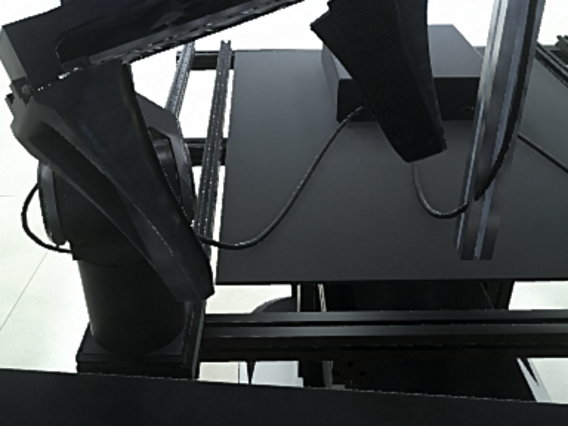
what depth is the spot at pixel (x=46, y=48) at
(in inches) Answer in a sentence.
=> The distance from the camera to the spot at pixel (x=46, y=48) is 6.6 in.
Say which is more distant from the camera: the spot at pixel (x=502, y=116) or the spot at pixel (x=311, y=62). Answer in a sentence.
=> Between the spot at pixel (x=502, y=116) and the spot at pixel (x=311, y=62), the more distant from the lens is the spot at pixel (x=311, y=62).
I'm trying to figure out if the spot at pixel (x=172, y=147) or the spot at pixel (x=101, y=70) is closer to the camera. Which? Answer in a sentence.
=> Between the spot at pixel (x=172, y=147) and the spot at pixel (x=101, y=70), the one more in the foreground is the spot at pixel (x=101, y=70).
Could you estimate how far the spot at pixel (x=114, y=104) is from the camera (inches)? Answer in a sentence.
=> The distance between the camera and the spot at pixel (x=114, y=104) comes out to 6.3 in.
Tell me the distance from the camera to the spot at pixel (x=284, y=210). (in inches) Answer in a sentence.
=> The camera is separated from the spot at pixel (x=284, y=210) by 26.9 in.
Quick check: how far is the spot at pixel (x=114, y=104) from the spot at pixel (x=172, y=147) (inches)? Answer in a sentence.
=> distance from the spot at pixel (x=114, y=104) to the spot at pixel (x=172, y=147) is roughly 10.2 in
